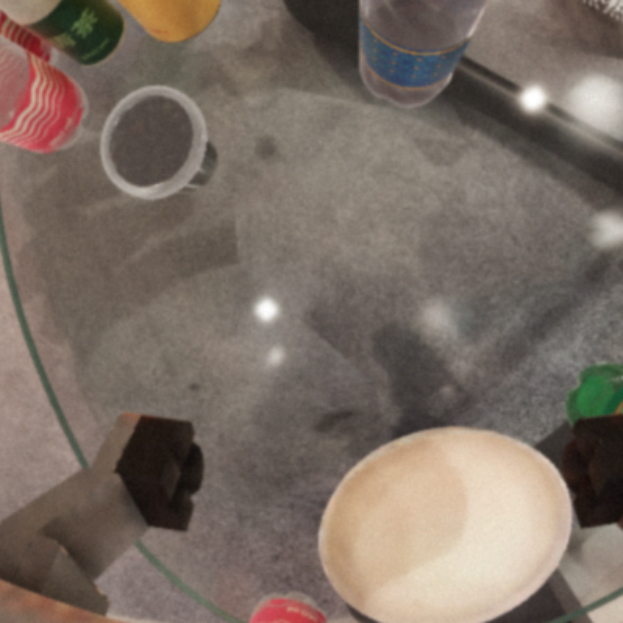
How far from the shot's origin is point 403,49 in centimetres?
20.6

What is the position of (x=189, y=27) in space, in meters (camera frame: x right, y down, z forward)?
(-0.097, -0.204, 0.310)

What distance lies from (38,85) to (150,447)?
286 millimetres

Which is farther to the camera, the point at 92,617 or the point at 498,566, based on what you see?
the point at 498,566

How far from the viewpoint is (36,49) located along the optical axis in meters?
0.30

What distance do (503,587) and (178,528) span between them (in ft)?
1.23

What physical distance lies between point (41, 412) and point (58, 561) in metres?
0.89

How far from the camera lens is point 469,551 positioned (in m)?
0.35

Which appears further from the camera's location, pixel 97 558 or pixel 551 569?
pixel 551 569

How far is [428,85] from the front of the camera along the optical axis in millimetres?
256

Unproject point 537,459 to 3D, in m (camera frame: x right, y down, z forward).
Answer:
(0.163, 0.115, 0.325)

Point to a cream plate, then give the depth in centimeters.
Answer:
[462, 564], 35.5 centimeters

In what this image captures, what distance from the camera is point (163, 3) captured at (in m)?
0.27

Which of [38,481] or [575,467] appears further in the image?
[38,481]

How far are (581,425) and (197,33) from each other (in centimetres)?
36.3

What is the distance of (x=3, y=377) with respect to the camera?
31.98 inches

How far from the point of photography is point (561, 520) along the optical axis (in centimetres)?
32.9

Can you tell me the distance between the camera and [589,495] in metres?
0.08
